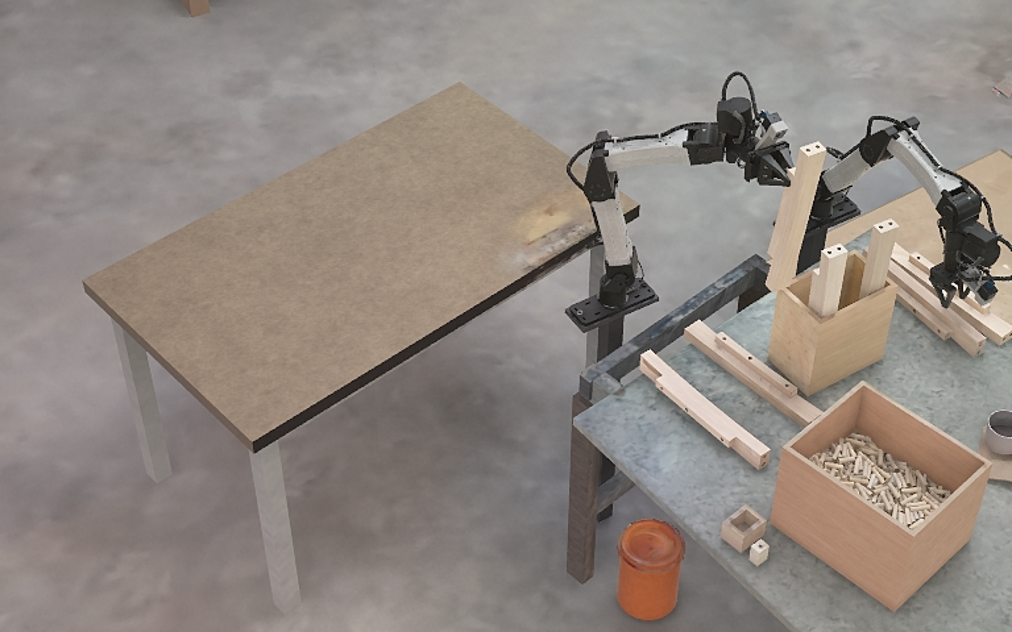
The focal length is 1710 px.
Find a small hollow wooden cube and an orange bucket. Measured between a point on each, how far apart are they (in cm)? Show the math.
Small hollow wooden cube: pixel (741, 523), depth ≈ 348.6 cm
Orange bucket: pixel (652, 590), depth ≈ 416.6 cm
Difference in the image plane ≈ 27.5 cm
Depth difference = 416.6 - 348.6 = 68.0 cm
Distance = sqrt(difference in the image plane^2 + depth difference^2) = sqrt(27.5^2 + 68.0^2) = 73.4 cm
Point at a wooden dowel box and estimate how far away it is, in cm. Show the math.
Position in the image: (826, 514)
Opposite edges: (798, 434), (959, 548)
Size in pixels = sqrt((959 - 798)^2 + (548 - 434)^2) = 197 px
Physical size ≈ 40.6 cm
Distance from the camera = focal length * physical size / size in pixels = 1710 * 40.6 / 197 = 352.4 cm
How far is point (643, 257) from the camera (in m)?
5.224
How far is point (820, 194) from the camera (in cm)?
406.3
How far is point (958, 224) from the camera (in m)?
3.702
